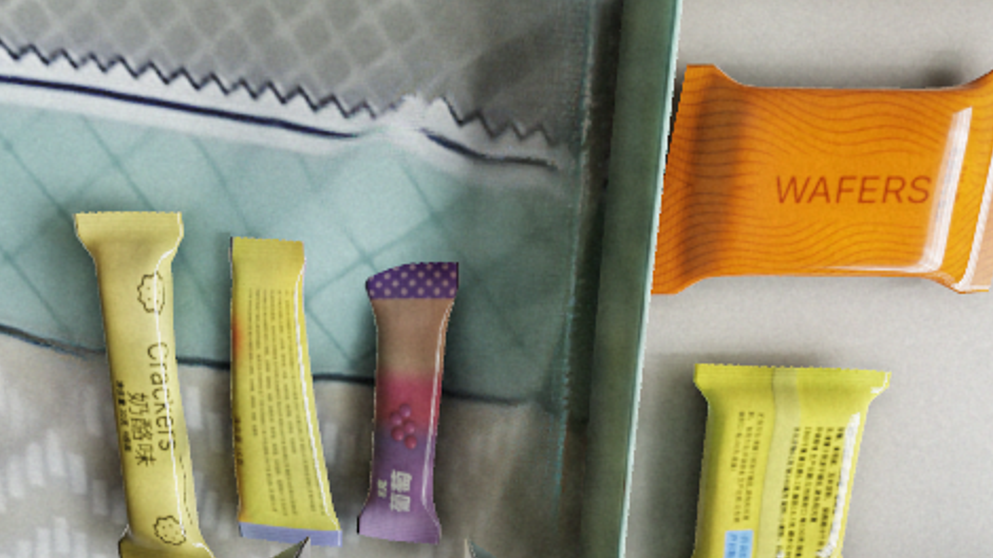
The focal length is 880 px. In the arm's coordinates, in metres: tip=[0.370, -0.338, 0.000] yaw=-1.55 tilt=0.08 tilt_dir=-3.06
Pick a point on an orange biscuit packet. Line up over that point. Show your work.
Orange biscuit packet: pixel (945, 159)
Where the gripper would land: (390, 428)
Offset right in the picture ≈ 0.160 m
Offset up in the picture ≈ 0.086 m
Picture right, in the arm's axes = (cos(yaw), sin(yaw)) = (cos(-1.55), sin(-1.55)) = (0.021, -1.000)
Picture up, in the arm's axes = (-sin(yaw), cos(yaw)) = (1.000, 0.021)
Move = offset right · picture right + offset up · picture up = 0.160 · (0.021, -1.000) + 0.086 · (1.000, 0.021) = (0.089, -0.158) m
New position = tip + move = (0.370, -0.338) + (0.089, -0.158) = (0.459, -0.496) m
Distance to move = √(0.089² + (-0.158)²) = 0.181 m
Lined up already (within 0.02 m)? 0.181 ≥ 0.02, so no
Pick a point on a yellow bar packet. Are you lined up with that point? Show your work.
Yellow bar packet: pixel (269, 432)
Where the gripper would land: (390, 428)
Offset right in the picture ≈ -0.040 m
Offset up in the picture ≈ -0.001 m
Picture right, in the arm's axes = (cos(yaw), sin(yaw)) = (cos(-1.55), sin(-1.55)) = (0.021, -1.000)
Picture up, in the arm's axes = (-sin(yaw), cos(yaw)) = (1.000, 0.021)
Move = offset right · picture right + offset up · picture up = -0.040 · (0.021, -1.000) + (-0.001) · (1.000, 0.021) = (-0.002, 0.040) m
New position = tip + move = (0.370, -0.338) + (-0.002, 0.040) = (0.368, -0.298) m
Distance to move = √((-0.002)² + 0.040²) = 0.040 m
Lined up (within 0.02 m)? 0.040 ≥ 0.02, so no
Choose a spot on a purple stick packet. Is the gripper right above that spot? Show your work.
Purple stick packet: pixel (402, 485)
Where the gripper would land: (390, 428)
Offset right in the picture ≈ 0.004 m
Offset up in the picture ≈ -0.021 m
Picture right, in the arm's axes = (cos(yaw), sin(yaw)) = (cos(-1.55), sin(-1.55)) = (0.021, -1.000)
Picture up, in the arm's axes = (-sin(yaw), cos(yaw)) = (1.000, 0.021)
Move = offset right · picture right + offset up · picture up = 0.004 · (0.021, -1.000) + (-0.021) · (1.000, 0.021) = (-0.021, -0.004) m
New position = tip + move = (0.370, -0.338) + (-0.021, -0.004) = (0.349, -0.342) m
Distance to move = √((-0.021)² + (-0.004)²) = 0.021 m
Lined up (within 0.02 m)? 0.021 ≥ 0.02, so no
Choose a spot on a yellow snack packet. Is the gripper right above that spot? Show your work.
Yellow snack packet: pixel (789, 499)
Where the gripper would land: (390, 428)
Offset right in the picture ≈ 0.132 m
Offset up in the picture ≈ -0.023 m
Picture right, in the arm's axes = (cos(yaw), sin(yaw)) = (cos(-1.55), sin(-1.55)) = (0.021, -1.000)
Picture up, in the arm's axes = (-sin(yaw), cos(yaw)) = (1.000, 0.021)
Move = offset right · picture right + offset up · picture up = 0.132 · (0.021, -1.000) + (-0.023) · (1.000, 0.021) = (-0.020, -0.132) m
New position = tip + move = (0.370, -0.338) + (-0.020, -0.132) = (0.350, -0.470) m
Distance to move = √((-0.020)² + (-0.132)²) = 0.134 m
Lined up (within 0.02 m)? 0.134 ≥ 0.02, so no
